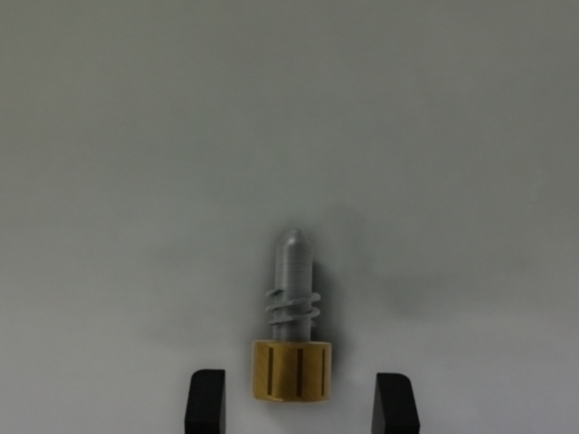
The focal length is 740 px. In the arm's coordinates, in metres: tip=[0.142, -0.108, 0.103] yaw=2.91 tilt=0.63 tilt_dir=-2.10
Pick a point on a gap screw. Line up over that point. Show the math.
Gap screw: at (306, 367)
Spot straight below the gripper: (290, 401)
Offset right in the image ≈ 0.004 m
Offset up in the image ≈ 0.008 m
Image right, in the arm's axes = (cos(yaw), sin(yaw)) = (cos(2.91), sin(2.91)) = (-0.973, 0.230)
Image up, in the arm's axes = (-sin(yaw), cos(yaw)) = (-0.230, -0.973)
Move = offset right × image right + offset up × image up = 0.004 × (-0.973, 0.230) + 0.008 × (-0.230, -0.973) = (-0.006, -0.007) m
New position = tip + move = (0.142, -0.108) + (-0.006, -0.007) = (0.136, -0.115) m
Distance to move = √((-0.006)² + (-0.007)²) = 0.009 m
Lined up before moving (within 0.02 m)? 0.009 < 0.02, so yes
